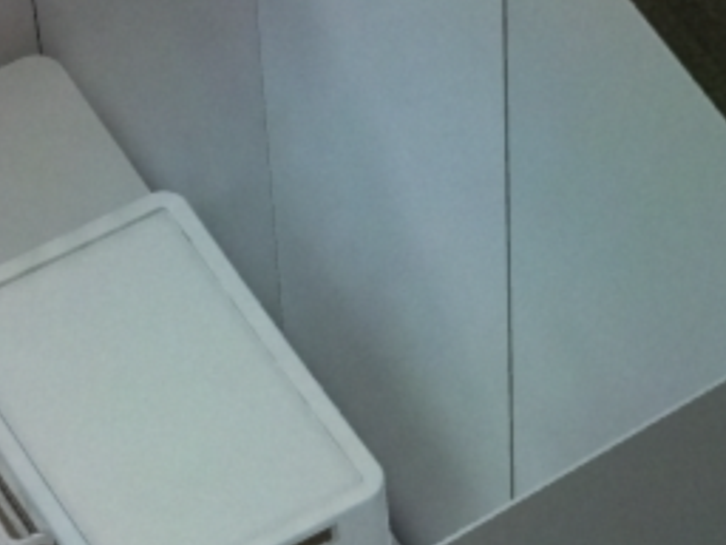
Now find how far the surface at (72, 461) is from the surface at (724, 475). I need it in m.

About 0.90 m apart.

What's the distance to the surface at (409, 276) from the camera position (m)?

Approximately 3.64 m.

Please report the distance between the lens and the surface at (387, 469). I need it in m.

Looks like 3.94 m.

Looking at this photo, is the surface at (724, 475) or the surface at (72, 461) farther from where the picture was taken?

The surface at (72, 461) sits farther back.

